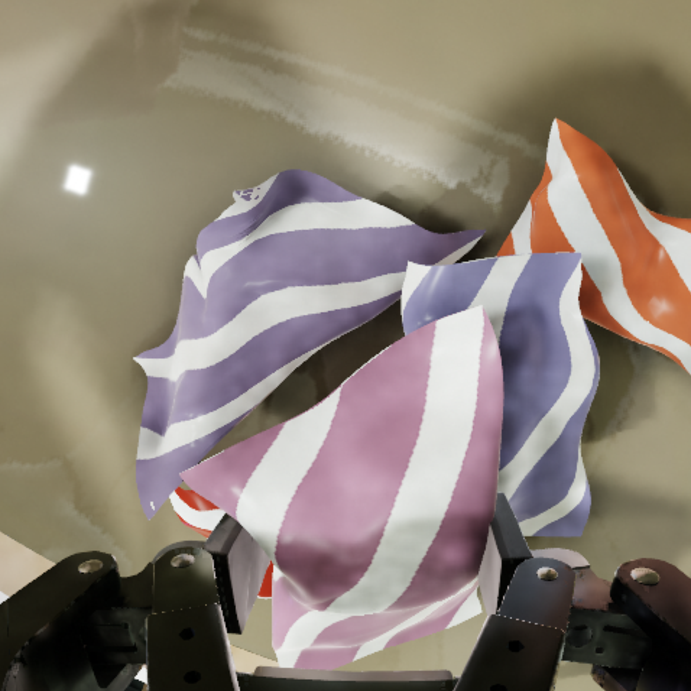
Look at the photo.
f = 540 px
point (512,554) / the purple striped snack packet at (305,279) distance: 9.0 cm
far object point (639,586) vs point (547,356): Point (547,356)
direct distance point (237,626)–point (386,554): 3.7 cm
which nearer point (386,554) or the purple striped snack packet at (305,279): Point (386,554)
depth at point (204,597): 8.5 cm
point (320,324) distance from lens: 15.2 cm
